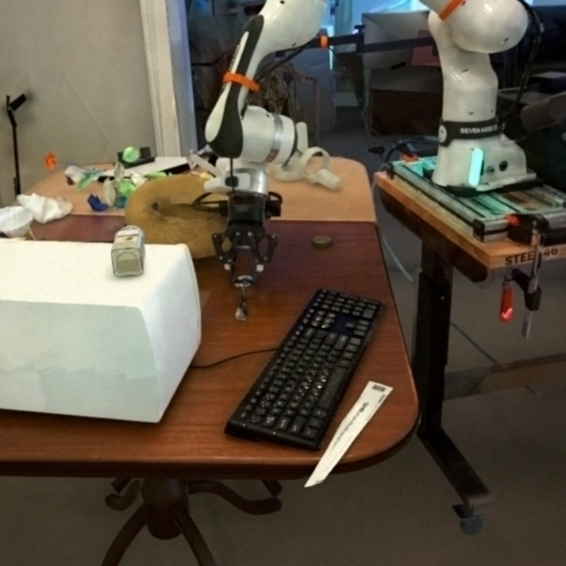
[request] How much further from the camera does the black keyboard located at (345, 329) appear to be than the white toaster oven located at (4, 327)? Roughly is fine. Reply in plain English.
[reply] The black keyboard located at (345, 329) is farther by 1 foot.
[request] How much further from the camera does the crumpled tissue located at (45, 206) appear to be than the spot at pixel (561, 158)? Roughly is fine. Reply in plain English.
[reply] The crumpled tissue located at (45, 206) is farther by 1 foot.
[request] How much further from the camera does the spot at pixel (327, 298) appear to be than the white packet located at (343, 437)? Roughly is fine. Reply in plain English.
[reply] The spot at pixel (327, 298) is farther by 1 foot.
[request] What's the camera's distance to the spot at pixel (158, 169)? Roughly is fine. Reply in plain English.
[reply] Roughly 7 feet.
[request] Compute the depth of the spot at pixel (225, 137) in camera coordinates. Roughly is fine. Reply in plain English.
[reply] Roughly 4 feet from the viewpoint.
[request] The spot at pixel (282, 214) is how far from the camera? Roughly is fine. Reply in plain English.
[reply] Somewhere near 6 feet.
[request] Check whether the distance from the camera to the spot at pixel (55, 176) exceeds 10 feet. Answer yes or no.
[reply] no
